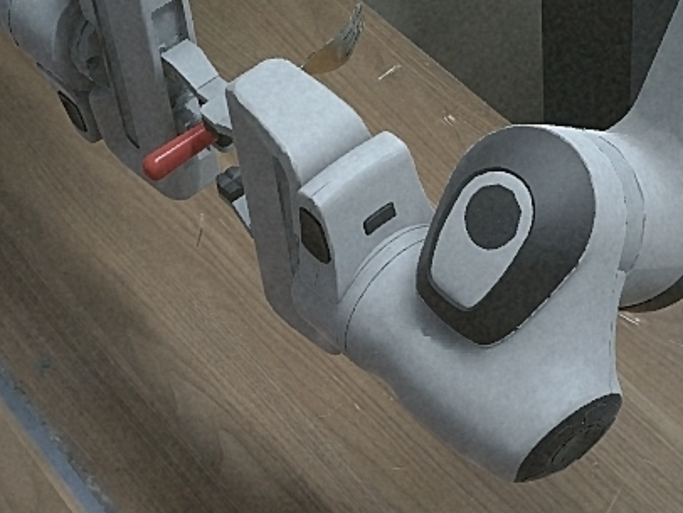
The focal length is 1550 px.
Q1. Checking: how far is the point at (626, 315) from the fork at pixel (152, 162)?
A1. 42.1 cm

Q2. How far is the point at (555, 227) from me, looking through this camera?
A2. 74.1 cm

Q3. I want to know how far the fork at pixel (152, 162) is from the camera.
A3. 91.9 cm

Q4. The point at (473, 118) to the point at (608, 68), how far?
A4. 29.5 cm

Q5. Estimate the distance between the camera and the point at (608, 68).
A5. 157.3 cm

